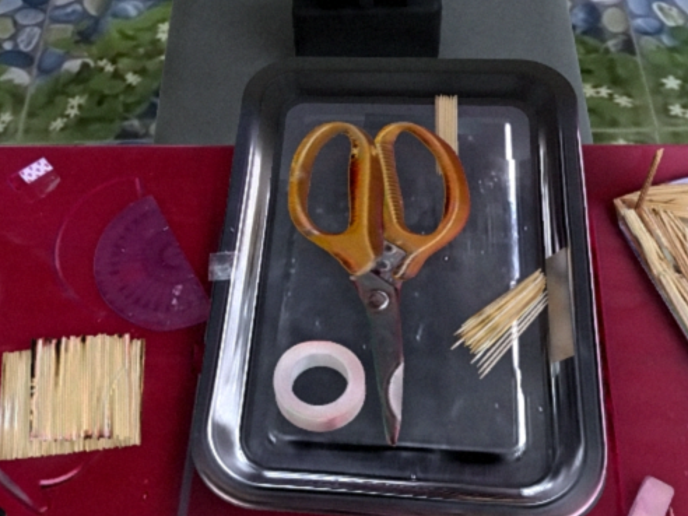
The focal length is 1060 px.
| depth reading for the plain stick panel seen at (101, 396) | 60 cm |
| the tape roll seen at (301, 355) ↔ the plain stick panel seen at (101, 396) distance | 11 cm |
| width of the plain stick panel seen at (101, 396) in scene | 6 cm |
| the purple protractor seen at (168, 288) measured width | 6 cm |
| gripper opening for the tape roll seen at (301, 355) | 5 cm |
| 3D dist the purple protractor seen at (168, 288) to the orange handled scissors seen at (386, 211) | 14 cm |
